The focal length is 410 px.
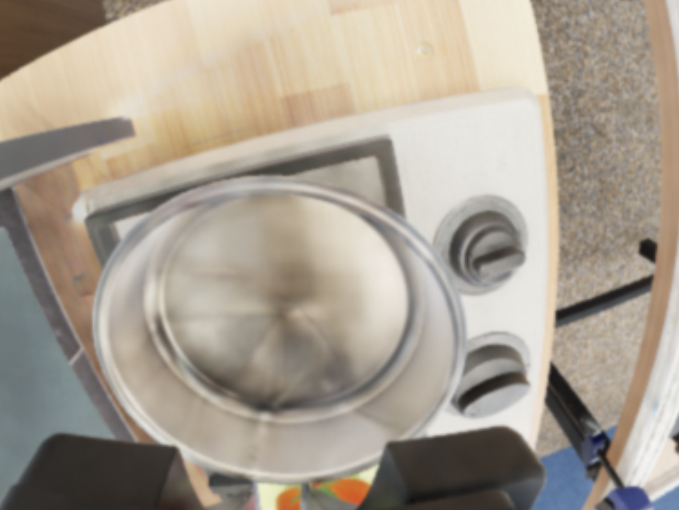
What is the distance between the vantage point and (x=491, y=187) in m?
0.17

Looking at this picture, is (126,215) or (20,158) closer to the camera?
(20,158)

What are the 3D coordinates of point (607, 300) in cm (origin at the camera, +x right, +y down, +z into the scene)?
(53.3, 9.0, 68.3)

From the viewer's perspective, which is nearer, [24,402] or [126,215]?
[24,402]

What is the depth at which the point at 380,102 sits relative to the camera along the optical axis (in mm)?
167

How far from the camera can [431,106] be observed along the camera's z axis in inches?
6.31

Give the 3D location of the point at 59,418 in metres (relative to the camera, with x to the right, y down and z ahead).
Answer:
(-0.110, 0.068, 0.126)

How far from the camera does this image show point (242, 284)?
0.390ft

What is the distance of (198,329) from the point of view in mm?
124

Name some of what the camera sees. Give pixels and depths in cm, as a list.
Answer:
- stove knob [474, 255]: 16.8 cm

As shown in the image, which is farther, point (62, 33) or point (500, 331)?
point (62, 33)

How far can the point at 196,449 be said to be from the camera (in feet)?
0.37

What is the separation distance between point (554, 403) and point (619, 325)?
60.1 centimetres

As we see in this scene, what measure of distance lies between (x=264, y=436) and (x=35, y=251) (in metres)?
0.16

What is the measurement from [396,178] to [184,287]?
9.0 cm

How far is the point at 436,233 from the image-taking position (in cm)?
17.7

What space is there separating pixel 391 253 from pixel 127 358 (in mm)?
83

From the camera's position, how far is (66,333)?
18.7 cm
